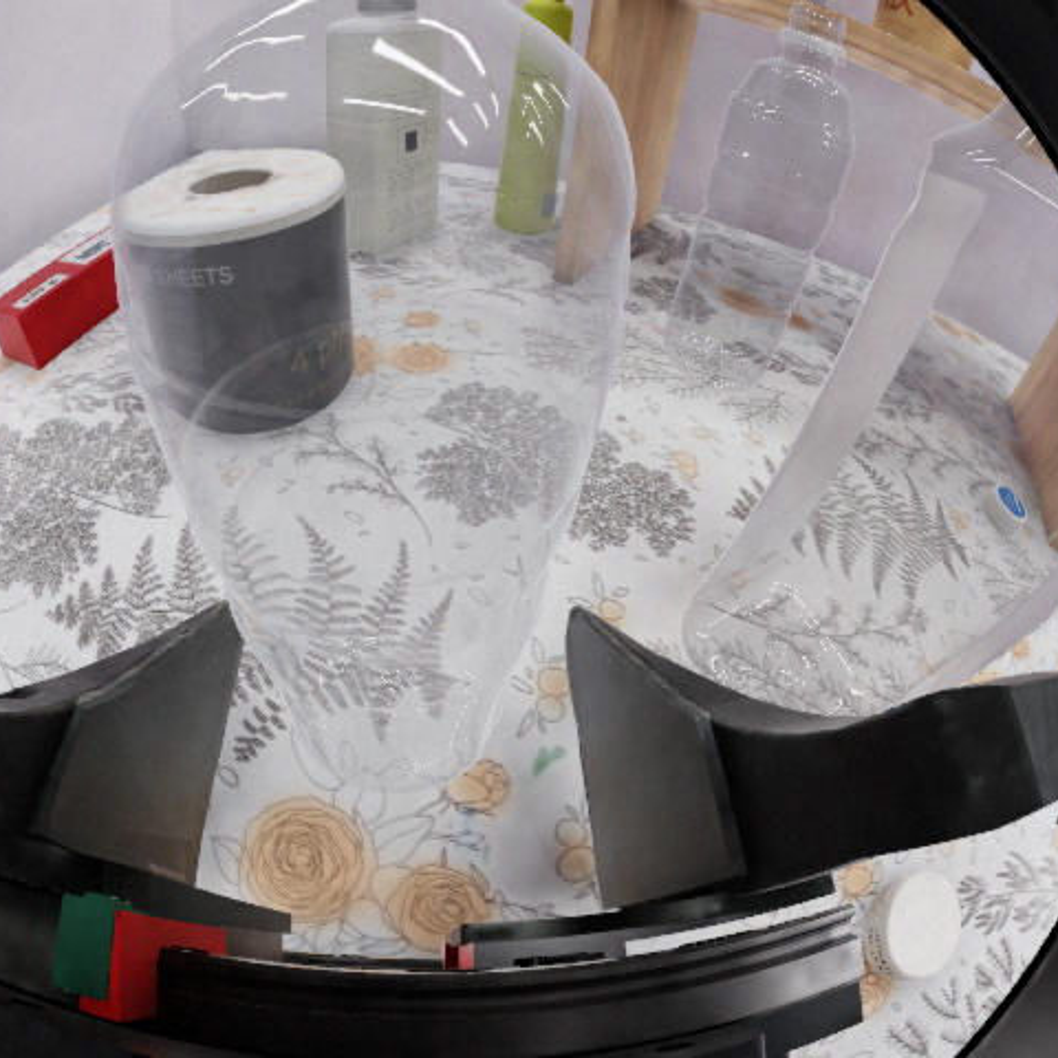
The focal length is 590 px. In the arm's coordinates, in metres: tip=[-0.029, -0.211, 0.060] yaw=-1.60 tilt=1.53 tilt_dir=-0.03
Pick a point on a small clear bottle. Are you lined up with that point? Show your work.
Small clear bottle: at (774, 144)
Going straight down, the gripper lands at: (405, 664)
Offset right in the picture ≈ 0.148 m
Offset up in the picture ≈ 0.161 m
Picture right, in the arm's axes = (cos(yaw), sin(yaw)) = (cos(-1.60), sin(-1.60)) = (-0.029, -1.000)
Picture up, in the arm's axes = (-sin(yaw), cos(yaw)) = (1.000, -0.029)
Move = offset right × picture right + offset up × picture up = 0.148 × (-0.029, -1.000) + 0.161 × (1.000, -0.029) = (0.157, -0.153) m
Target = tip + move = (-0.029, -0.211) + (0.157, -0.153) = (0.128, -0.364) m
Distance to move = √(0.157² + (-0.153)²) = 0.219 m
Lined up (within 0.02 m)? 0.219 ≥ 0.02, so no
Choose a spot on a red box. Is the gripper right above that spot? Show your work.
Red box: at (58, 292)
Going straight down, the gripper lands at: (405, 664)
Offset right in the picture ≈ -0.215 m
Offset up in the picture ≈ 0.208 m
Picture right, in the arm's axes = (cos(yaw), sin(yaw)) = (cos(-1.60), sin(-1.60)) = (-0.029, -1.000)
Picture up, in the arm's axes = (-sin(yaw), cos(yaw)) = (1.000, -0.029)
Move = offset right × picture right + offset up × picture up = -0.215 × (-0.029, -1.000) + 0.208 × (1.000, -0.029) = (0.214, 0.209) m
Target = tip + move = (-0.029, -0.211) + (0.214, 0.209) = (0.185, -0.002) m
Distance to move = √(0.214² + 0.209²) = 0.299 m
Lined up (within 0.02 m)? 0.299 ≥ 0.02, so no
